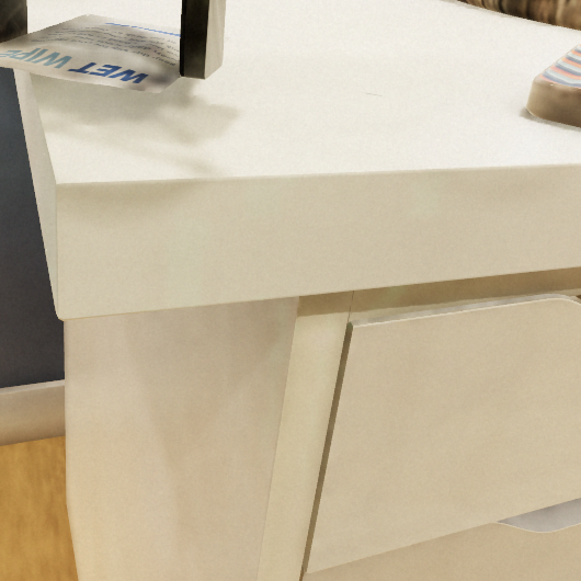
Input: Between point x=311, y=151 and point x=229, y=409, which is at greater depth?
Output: point x=229, y=409
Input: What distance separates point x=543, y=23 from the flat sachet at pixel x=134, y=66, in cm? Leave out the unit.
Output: 33.6
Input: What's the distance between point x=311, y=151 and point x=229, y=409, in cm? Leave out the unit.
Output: 11.8
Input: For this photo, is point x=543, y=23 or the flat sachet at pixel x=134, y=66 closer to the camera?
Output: flat sachet at pixel x=134, y=66
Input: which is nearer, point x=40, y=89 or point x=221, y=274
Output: point x=221, y=274
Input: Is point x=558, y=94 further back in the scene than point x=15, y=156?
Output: nope
